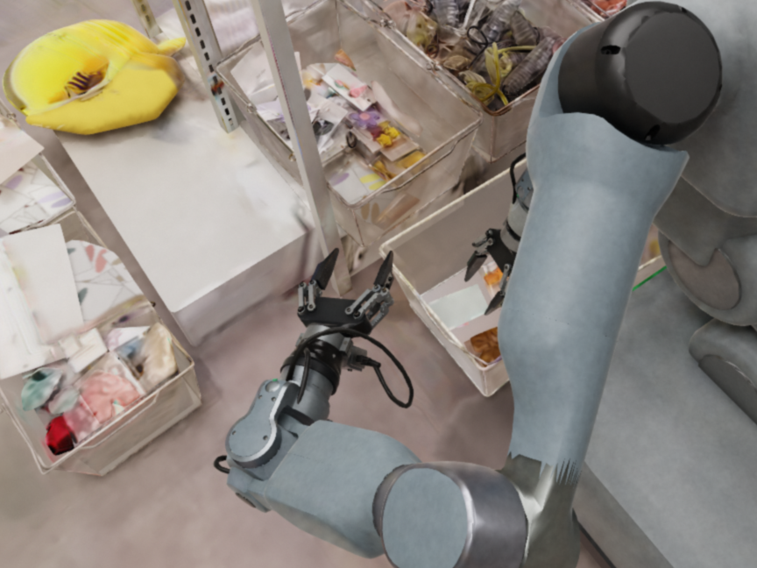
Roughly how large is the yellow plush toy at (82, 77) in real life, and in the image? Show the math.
Real size ~ 31.5 cm
Edge pixels: (3, 77), (184, 77)
Size in pixels = 184 - 3 = 181 px
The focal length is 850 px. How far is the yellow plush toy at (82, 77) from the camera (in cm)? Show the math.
Depth = focal length * real size / size in pixels = 850 * 31.5 / 181 = 147.9 cm
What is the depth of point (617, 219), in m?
0.593
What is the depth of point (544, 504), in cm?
58.7
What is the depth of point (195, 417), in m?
1.327
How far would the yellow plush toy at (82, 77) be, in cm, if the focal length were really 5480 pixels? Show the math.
Depth = focal length * real size / size in pixels = 5480 * 31.5 / 181 = 953.7 cm
